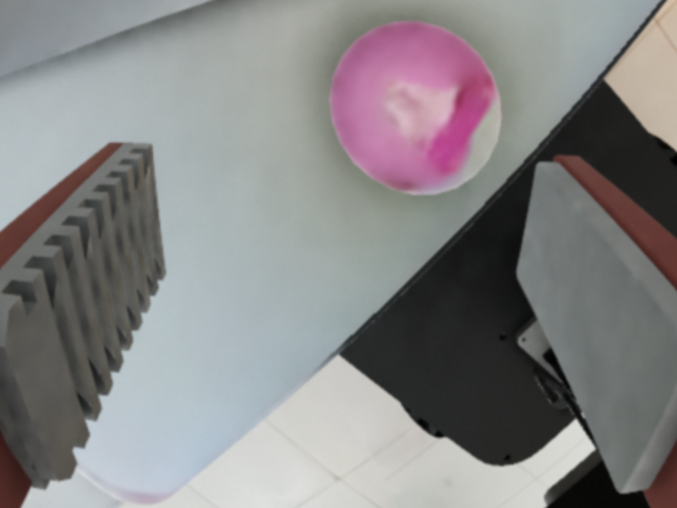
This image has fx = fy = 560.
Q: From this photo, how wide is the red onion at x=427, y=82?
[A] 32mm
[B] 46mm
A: B
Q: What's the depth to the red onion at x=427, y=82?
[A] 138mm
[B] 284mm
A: A
